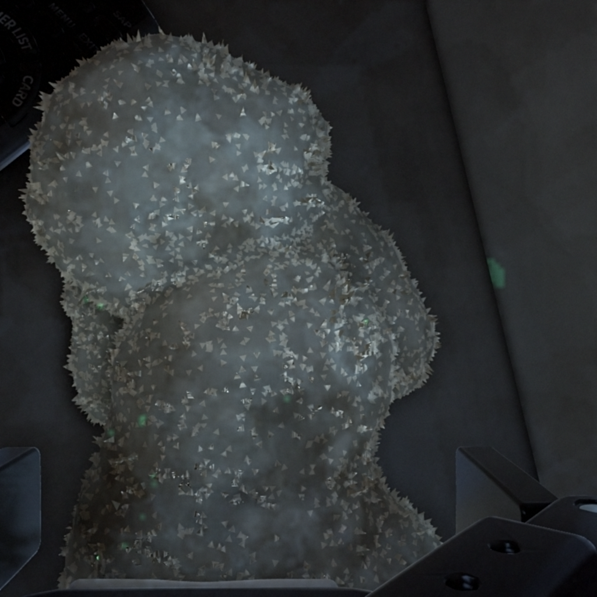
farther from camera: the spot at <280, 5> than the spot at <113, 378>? Yes.
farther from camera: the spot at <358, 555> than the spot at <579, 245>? No.
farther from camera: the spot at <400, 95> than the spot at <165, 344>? Yes.
